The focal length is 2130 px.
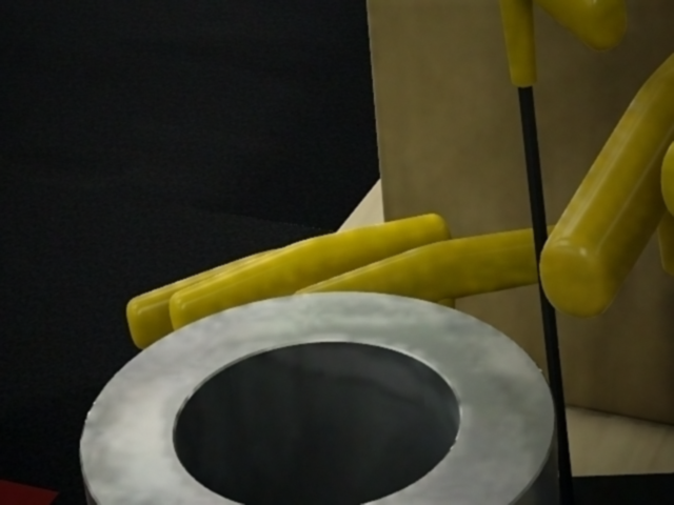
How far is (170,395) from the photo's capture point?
0.458 metres

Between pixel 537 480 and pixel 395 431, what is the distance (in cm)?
6.1

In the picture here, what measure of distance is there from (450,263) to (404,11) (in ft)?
0.399

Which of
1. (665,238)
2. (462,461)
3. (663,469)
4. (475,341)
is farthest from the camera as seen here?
(663,469)

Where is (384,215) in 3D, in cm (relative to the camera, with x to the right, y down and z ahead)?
(1.6, -1.2, 69.0)

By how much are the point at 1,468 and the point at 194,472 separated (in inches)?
68.57

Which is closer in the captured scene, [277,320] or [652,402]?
[277,320]

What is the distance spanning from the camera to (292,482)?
0.491 metres

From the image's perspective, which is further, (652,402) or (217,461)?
(652,402)

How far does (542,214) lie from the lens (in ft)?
1.683

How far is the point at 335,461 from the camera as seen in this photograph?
0.489 metres

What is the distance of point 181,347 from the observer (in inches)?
18.64

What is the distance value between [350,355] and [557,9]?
0.089 m

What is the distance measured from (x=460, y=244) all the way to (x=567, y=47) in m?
0.101

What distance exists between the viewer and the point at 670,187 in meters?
0.428

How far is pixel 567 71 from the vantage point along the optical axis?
633 mm

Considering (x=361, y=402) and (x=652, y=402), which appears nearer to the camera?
(x=361, y=402)

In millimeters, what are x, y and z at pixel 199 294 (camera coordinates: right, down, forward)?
(-36, 11, 558)

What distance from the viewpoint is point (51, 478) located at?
2.150 metres

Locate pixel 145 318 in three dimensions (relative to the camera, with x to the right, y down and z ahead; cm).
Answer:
(-5.2, 1.8, 57.5)

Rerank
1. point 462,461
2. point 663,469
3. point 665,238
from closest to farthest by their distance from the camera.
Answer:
point 462,461 < point 665,238 < point 663,469

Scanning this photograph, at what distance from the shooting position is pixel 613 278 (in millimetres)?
445
